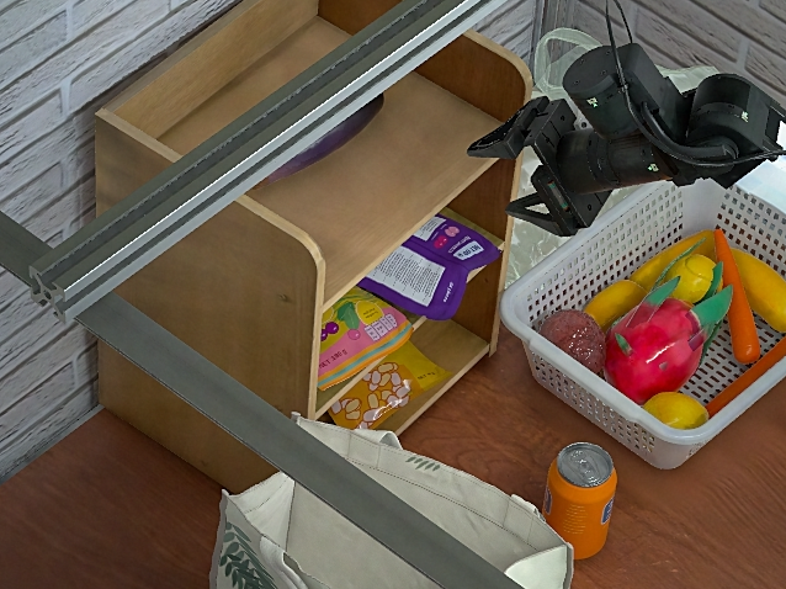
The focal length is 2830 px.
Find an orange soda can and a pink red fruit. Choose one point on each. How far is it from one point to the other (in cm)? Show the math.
Orange soda can: at (567, 492), depth ≈ 268.8 cm
Pink red fruit: at (652, 362), depth ≈ 283.8 cm
Offset in the image plane ≈ 15.0 cm
Depth offset = 283.8 - 268.8 = 15.0 cm
Total distance = sqrt(offset in the image plane^2 + depth offset^2) = sqrt(15.0^2 + 15.0^2) = 21.2 cm
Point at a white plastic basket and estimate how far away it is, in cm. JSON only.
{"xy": [514, 317], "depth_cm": 282.9}
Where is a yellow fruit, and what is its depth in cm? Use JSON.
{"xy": [782, 311], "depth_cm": 295.8}
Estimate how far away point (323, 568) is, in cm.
267.7
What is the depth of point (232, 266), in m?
2.558
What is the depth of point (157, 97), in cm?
261.1
